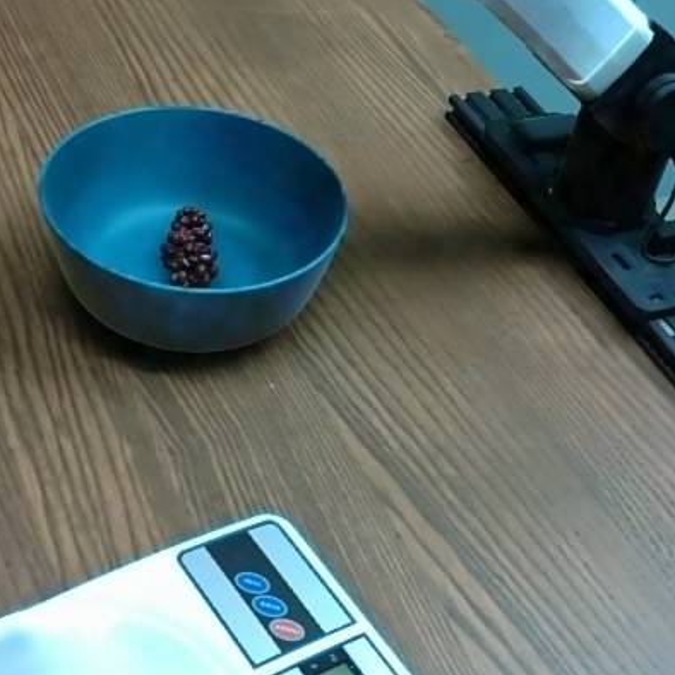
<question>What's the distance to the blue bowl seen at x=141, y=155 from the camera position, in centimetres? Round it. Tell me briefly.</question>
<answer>About 75 centimetres from the camera.</answer>
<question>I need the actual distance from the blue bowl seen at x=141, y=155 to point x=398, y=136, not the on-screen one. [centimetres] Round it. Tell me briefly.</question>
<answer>21 centimetres or so.</answer>
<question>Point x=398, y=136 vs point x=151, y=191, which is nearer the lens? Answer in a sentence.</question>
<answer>Point x=151, y=191 is closer to the camera.</answer>
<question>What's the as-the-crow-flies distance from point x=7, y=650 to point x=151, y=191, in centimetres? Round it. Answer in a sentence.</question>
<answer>I'd say 34 centimetres.</answer>
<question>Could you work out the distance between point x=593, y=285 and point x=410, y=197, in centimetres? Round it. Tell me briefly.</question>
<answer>~14 centimetres</answer>
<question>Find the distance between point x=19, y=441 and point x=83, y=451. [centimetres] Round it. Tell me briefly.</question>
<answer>Somewhere around 3 centimetres.</answer>
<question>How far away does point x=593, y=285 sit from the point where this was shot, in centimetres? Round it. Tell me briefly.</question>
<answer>About 78 centimetres.</answer>
